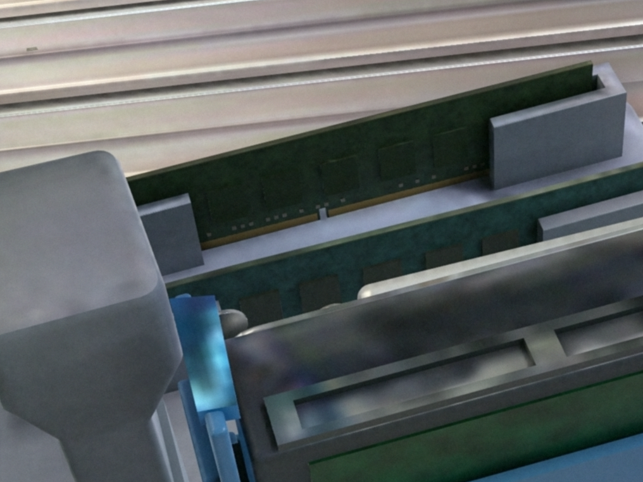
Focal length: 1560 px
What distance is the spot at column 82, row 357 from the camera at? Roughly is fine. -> I'd estimate 21 cm.
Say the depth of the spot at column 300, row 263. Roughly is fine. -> The camera is 35 cm from the spot at column 300, row 263.
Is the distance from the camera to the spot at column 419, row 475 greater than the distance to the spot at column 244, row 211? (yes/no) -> no
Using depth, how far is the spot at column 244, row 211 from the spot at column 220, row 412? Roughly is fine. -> Around 23 cm.
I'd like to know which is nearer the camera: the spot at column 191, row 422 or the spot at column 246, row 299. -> The closer one is the spot at column 191, row 422.
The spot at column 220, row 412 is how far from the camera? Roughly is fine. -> 16 cm from the camera.
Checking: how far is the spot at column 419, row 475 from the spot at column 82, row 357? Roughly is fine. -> 6 cm
